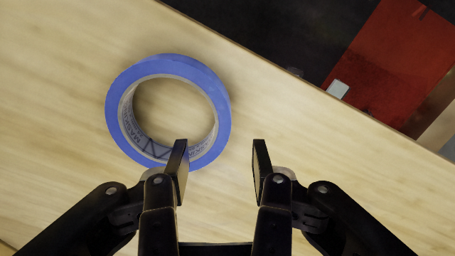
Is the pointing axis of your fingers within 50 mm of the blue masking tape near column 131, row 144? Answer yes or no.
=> No.
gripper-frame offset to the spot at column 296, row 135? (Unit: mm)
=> Right by 70 mm, down by 26 mm, forward by 67 mm.
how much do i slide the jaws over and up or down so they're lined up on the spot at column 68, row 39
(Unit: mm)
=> Left by 121 mm, up by 60 mm.
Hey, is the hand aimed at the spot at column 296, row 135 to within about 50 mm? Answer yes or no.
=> No.
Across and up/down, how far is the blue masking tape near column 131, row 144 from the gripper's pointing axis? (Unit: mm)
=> Left by 77 mm, down by 21 mm.
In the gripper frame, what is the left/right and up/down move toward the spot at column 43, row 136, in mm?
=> Left by 172 mm, down by 28 mm.
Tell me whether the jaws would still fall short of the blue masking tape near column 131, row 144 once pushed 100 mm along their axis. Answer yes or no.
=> No.
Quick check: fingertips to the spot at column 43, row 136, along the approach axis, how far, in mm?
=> Roughly 69 mm.
